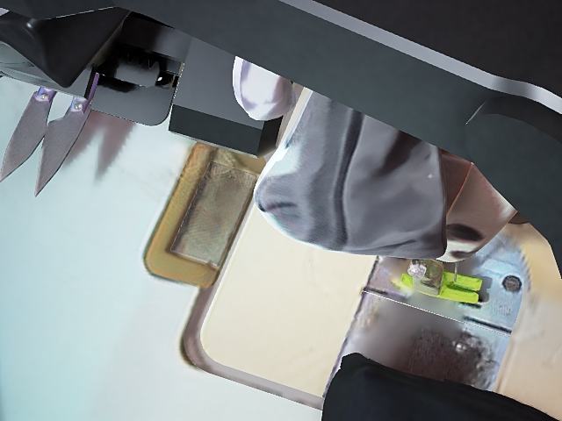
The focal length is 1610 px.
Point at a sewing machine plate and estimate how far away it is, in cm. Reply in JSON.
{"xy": [452, 350], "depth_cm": 64.8}
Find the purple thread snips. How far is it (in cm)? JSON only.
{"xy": [65, 129], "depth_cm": 65.7}
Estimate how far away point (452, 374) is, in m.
0.644
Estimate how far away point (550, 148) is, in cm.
31.2
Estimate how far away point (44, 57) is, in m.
0.460
